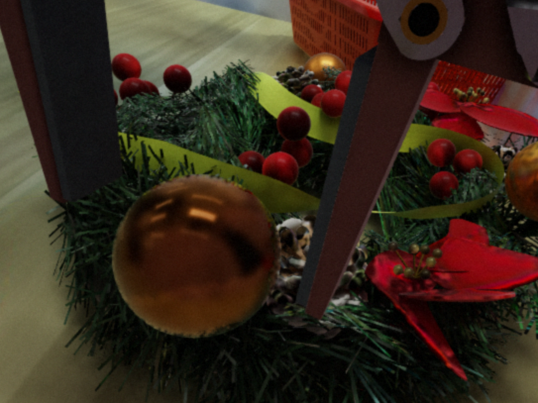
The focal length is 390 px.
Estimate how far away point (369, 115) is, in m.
0.066
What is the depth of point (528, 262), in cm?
14.8
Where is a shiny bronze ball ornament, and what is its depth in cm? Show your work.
Location: (199, 231)
Opposite edges: (112, 255), (281, 255)
Size in the image = 281 − 112 = 169 px
Actual size ≈ 4.4 cm
Distance from the camera = focal length × actual size / size in the image = 390 × 4.4 / 169 = 10.2 cm
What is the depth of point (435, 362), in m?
0.137
